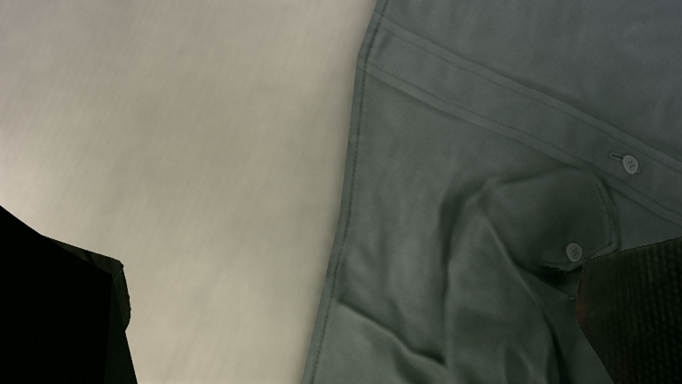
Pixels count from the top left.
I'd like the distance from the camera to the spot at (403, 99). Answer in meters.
0.30 m
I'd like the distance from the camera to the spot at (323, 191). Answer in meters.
0.29 m
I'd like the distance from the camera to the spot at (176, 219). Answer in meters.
0.28 m
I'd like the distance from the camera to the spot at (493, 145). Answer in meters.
0.29 m
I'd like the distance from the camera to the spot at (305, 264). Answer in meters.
0.29 m
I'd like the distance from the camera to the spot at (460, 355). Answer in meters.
0.27 m
